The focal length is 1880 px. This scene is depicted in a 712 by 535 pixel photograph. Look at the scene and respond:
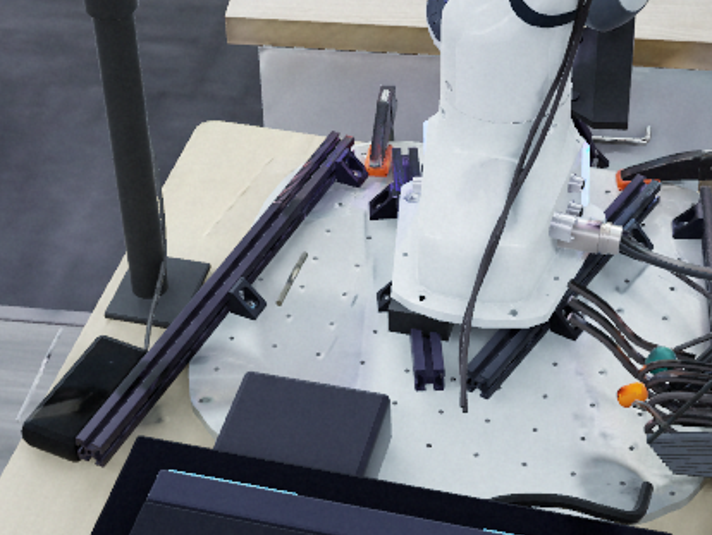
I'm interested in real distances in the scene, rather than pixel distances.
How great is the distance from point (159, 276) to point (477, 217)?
0.968 ft

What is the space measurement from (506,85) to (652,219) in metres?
0.28

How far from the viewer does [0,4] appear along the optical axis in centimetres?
365.7

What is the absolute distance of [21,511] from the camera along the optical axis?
5.013 feet

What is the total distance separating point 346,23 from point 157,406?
59.3 centimetres

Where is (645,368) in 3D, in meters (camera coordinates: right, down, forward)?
(0.231, 0.081, 1.512)

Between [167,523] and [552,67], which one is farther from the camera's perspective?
[552,67]

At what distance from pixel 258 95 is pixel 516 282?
1.87 metres

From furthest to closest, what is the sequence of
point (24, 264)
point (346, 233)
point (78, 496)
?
point (24, 264)
point (346, 233)
point (78, 496)

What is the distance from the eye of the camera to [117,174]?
5.302 ft

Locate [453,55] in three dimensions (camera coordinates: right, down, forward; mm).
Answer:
(80, -174, 1562)

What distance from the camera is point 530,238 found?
5.196 ft

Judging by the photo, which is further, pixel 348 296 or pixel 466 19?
pixel 348 296

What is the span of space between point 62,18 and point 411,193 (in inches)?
80.03

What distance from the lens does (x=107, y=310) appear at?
169.5cm

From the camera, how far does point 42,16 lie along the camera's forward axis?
11.880ft

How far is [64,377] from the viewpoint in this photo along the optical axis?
1.61 metres

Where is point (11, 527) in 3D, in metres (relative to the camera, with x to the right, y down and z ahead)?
(-0.281, 0.211, 1.516)

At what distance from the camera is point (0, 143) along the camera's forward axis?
3.32 meters

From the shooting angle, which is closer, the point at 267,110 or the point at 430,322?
the point at 430,322

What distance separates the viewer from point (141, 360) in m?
1.60

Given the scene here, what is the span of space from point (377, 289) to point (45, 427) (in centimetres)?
33.2

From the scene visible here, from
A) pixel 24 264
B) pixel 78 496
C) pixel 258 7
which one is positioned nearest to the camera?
pixel 78 496
